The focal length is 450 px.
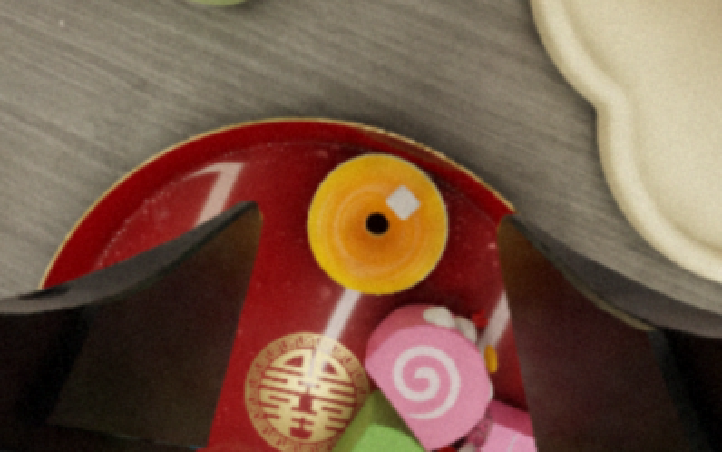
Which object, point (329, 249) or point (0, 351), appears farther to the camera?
point (329, 249)

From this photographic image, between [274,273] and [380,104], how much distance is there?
0.110m

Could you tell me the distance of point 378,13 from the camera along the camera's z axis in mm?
233

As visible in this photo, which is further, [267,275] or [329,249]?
[267,275]

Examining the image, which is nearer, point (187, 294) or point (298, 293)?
point (187, 294)

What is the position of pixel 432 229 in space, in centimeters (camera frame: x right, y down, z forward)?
(3.3, 0.1, 20.6)

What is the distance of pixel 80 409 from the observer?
0.071 meters

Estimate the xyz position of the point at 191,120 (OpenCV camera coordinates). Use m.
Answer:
(-0.096, -0.060, 0.249)

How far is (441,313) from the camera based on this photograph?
0.216 meters

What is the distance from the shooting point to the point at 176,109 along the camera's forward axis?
0.816 feet

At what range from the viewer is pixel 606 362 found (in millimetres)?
79

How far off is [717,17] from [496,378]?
0.218 metres

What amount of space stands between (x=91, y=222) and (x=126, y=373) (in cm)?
18.5

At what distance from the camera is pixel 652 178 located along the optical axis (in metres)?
0.228

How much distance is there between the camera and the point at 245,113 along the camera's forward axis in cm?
24.6

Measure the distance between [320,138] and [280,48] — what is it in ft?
0.184

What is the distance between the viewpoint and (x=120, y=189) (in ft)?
0.757
